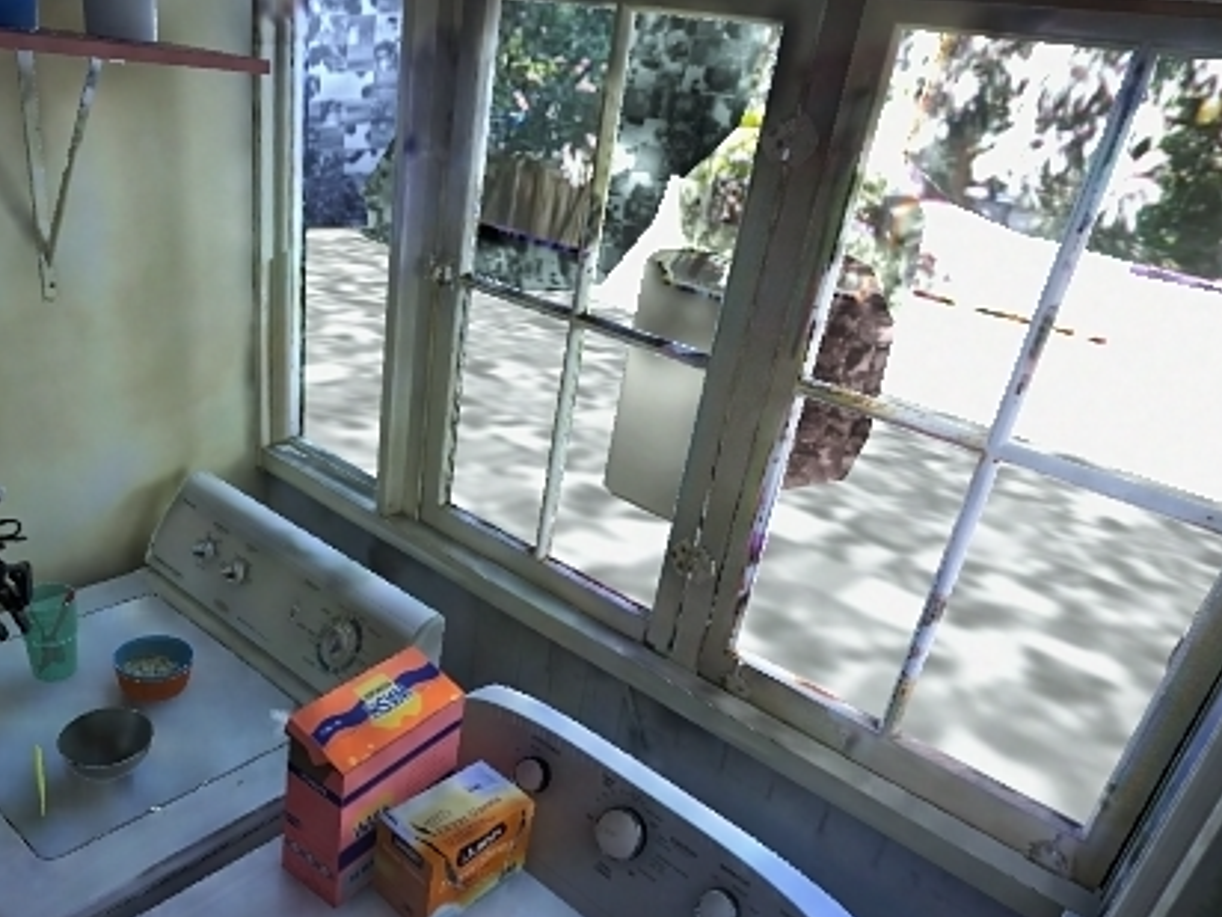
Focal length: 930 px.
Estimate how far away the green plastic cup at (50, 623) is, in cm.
146.0
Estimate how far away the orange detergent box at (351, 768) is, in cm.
119.5
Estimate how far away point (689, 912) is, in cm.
115.1
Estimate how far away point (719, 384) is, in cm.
128.4
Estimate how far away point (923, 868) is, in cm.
124.8
